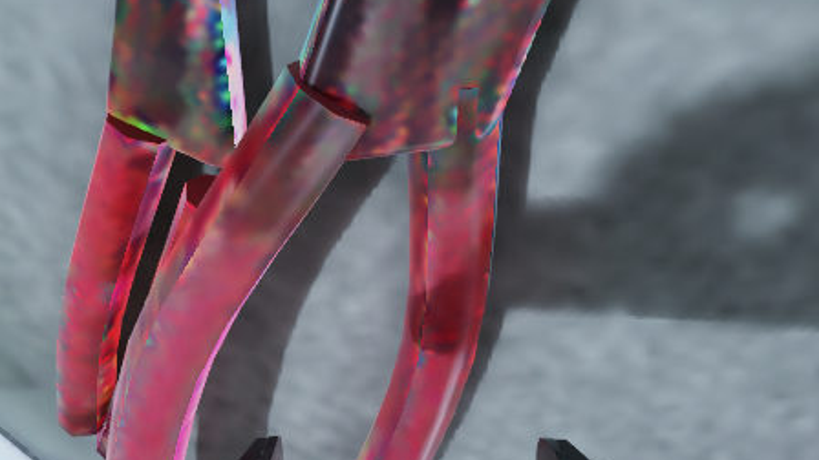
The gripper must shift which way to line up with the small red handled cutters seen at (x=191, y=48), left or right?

Left

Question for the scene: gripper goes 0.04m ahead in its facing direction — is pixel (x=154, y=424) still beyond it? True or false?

False

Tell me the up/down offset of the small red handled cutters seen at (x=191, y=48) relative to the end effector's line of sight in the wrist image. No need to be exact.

0.05m up

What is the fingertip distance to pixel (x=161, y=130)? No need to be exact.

0.05m

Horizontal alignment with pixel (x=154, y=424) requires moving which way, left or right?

Left

